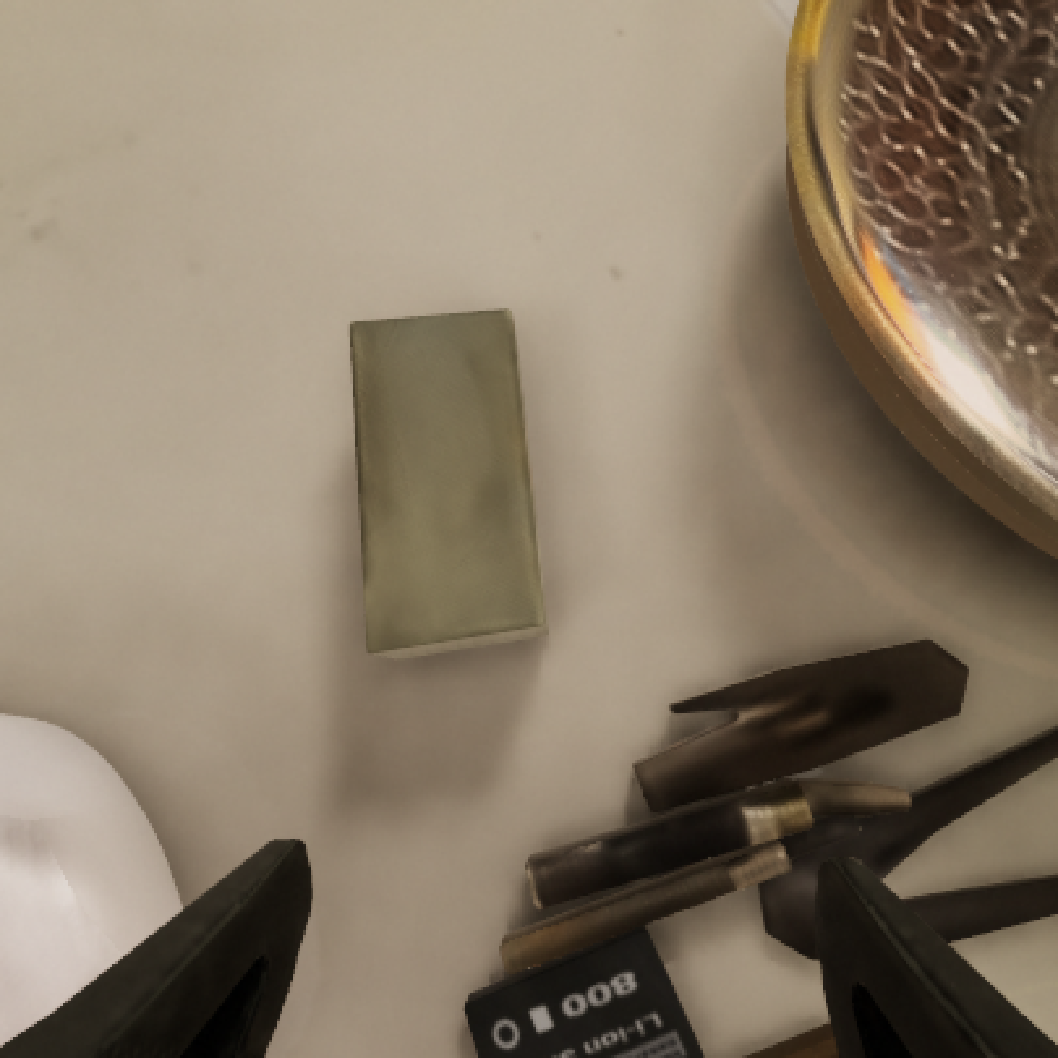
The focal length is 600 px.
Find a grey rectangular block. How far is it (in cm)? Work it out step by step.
Position in the image: (461, 489)
Edges: (430, 316), (458, 649)
Size in pixels = √((458 − 430)² + (649 − 316)²) = 334 px
Real size ≈ 10.7 cm
Depth = focal length × real size / size in pixels = 600 × 10.7 / 334 = 19.2 cm
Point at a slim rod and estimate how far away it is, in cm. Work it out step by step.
Position in the image: (630, 907)
Edges: (501, 956), (859, 825)
Size in pixels = √((859 − 501)² + (956 − 825)²) = 381 px
Real size ≈ 10.9 cm
Depth = focal length × real size / size in pixels = 600 × 10.9 / 381 = 17.2 cm
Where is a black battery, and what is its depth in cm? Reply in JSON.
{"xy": [573, 1007], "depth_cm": 16.5}
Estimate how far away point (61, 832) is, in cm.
14.9
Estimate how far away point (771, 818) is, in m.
0.171
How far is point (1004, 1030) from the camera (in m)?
0.059
